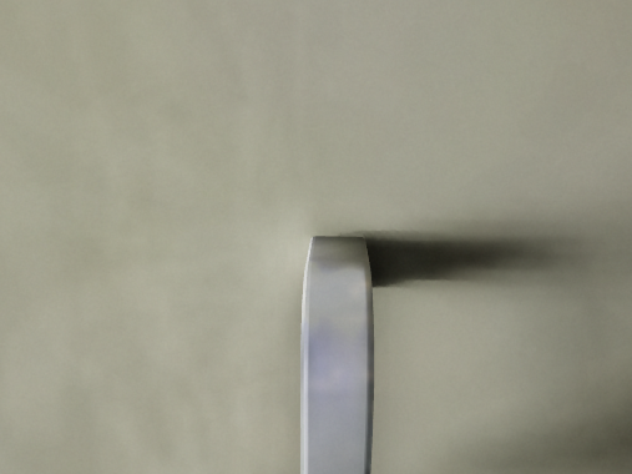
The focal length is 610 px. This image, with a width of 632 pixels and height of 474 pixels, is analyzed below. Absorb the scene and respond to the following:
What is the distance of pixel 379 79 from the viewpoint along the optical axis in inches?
3.84

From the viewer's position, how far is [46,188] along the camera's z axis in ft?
0.336

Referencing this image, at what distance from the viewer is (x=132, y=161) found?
10.1 centimetres

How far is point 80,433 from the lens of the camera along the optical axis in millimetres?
112

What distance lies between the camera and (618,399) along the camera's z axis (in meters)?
0.108

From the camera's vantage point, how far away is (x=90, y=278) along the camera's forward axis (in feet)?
0.346

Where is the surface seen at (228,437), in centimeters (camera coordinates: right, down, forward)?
(-1.6, 3.8, 11.1)

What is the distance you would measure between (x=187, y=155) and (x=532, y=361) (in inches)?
2.83

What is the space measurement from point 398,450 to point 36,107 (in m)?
0.091

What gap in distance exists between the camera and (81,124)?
0.100 metres

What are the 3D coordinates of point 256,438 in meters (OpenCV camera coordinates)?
(-0.011, 0.038, 0.111)

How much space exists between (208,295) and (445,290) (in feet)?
0.135

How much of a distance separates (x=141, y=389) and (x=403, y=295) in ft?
0.168

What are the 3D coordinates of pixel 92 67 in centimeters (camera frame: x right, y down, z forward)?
(-3.9, -2.9, 9.8)

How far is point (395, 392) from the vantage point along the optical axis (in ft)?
0.355

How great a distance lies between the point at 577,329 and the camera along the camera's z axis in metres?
0.105
